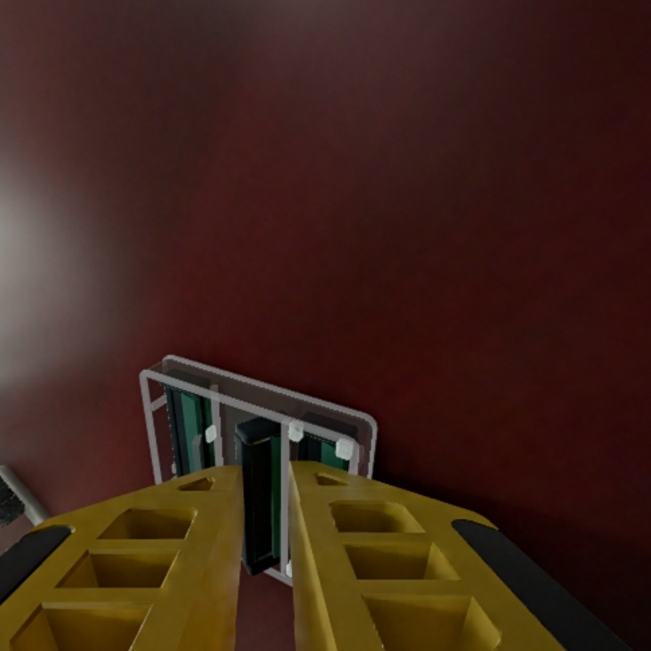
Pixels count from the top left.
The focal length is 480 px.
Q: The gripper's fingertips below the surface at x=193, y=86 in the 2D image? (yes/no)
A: Yes.
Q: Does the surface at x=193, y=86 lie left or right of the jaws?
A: From what I can see, left.
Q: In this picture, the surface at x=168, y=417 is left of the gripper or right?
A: Left for the surface at x=168, y=417.
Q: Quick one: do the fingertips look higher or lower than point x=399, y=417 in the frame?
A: In the frame, the fingertips appear lower than point x=399, y=417.
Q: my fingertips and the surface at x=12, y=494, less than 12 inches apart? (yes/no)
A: yes
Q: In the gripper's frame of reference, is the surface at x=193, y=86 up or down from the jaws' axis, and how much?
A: It's 2.8 inches up in the gripper's frame.
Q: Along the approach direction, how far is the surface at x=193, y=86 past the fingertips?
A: It's 0.9 inches.
